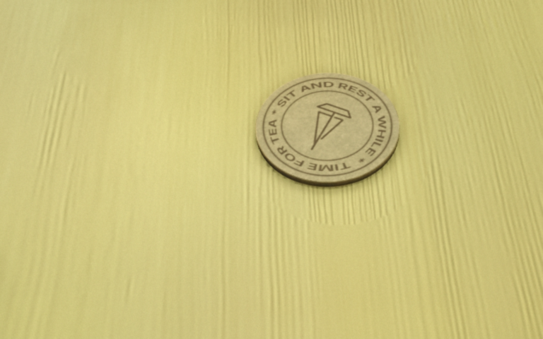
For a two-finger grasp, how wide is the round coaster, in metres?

0.097 meters

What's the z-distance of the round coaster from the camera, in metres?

0.518 meters

